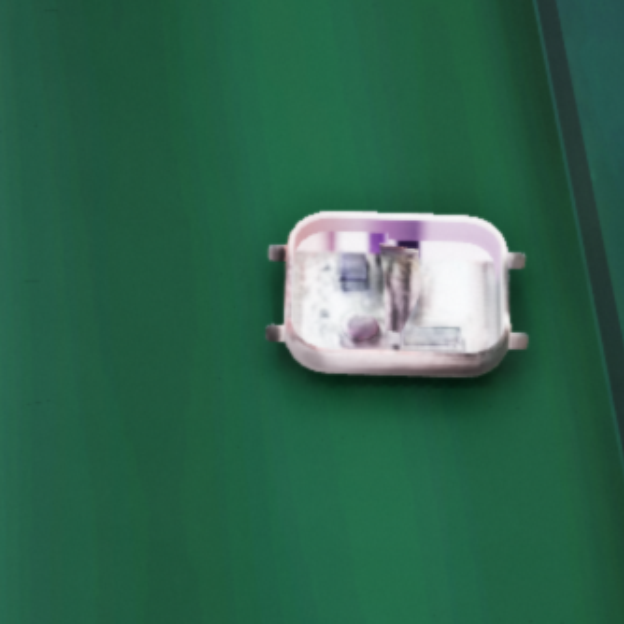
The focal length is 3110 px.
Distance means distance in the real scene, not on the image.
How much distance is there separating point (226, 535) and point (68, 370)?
0.05 meters

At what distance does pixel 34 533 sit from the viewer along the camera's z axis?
1.979 ft

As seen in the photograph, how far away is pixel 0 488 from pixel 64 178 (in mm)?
84

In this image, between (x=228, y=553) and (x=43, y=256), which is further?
(x=43, y=256)

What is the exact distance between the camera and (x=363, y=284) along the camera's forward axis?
64.1 centimetres

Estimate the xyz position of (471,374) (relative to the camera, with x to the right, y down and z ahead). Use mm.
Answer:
(32, 13, 627)

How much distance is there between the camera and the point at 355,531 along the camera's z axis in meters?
0.60

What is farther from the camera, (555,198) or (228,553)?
(555,198)

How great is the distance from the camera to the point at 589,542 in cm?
60.5

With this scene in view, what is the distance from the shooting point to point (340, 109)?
0.68m

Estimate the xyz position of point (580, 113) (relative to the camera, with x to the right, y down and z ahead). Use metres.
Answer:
(0.059, -0.044, 0.683)

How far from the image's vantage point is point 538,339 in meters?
0.64

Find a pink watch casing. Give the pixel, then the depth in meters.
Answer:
(400, 286), 0.634 meters

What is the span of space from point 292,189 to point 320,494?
0.08 m

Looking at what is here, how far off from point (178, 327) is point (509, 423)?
2.80 inches

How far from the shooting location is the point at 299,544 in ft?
1.98

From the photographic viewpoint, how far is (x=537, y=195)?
26.23 inches
